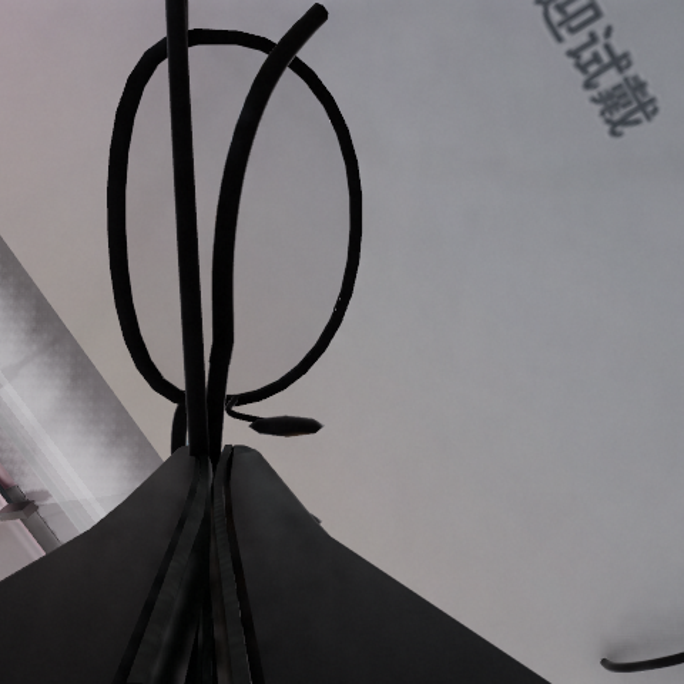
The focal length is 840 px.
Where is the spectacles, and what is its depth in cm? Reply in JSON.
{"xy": [230, 238], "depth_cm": 9.9}
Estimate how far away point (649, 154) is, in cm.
16.5
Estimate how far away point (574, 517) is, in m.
0.22
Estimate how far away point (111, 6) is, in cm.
22.2
